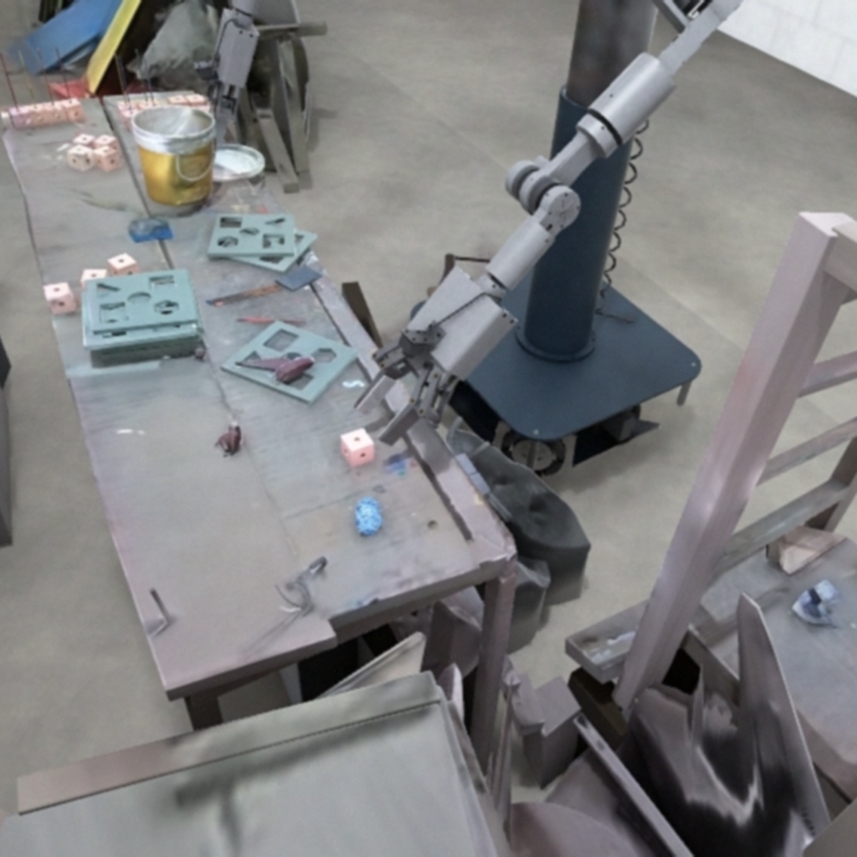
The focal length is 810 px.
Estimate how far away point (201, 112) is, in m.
1.351
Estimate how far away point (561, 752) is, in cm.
132.3
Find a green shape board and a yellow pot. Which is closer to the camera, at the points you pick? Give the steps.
Green shape board: at (319, 378), depth ≈ 107.2 cm
Yellow pot: at (188, 164), depth ≈ 130.7 cm
Compare the depths: 107.2 < 130.7
Answer: green shape board
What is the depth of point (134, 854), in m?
0.485
